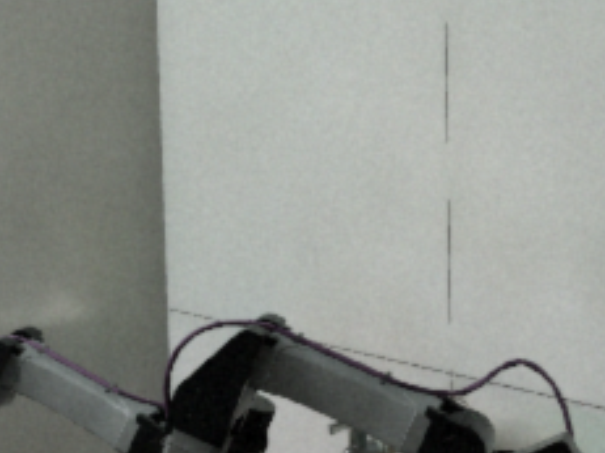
Operator: Give me the depth of the point at 121,252.
Robot: about 314 centimeters
Operator: Which is at a greater distance from the camera, the point at 525,129 or the point at 100,79?
Robot: the point at 100,79
Operator: Does the point at 362,236 lie farther from the camera than the point at 603,236? Yes or no?
Robot: yes
Operator: What's the distance to the point at 593,318 from the camera position?
Robot: about 241 centimeters
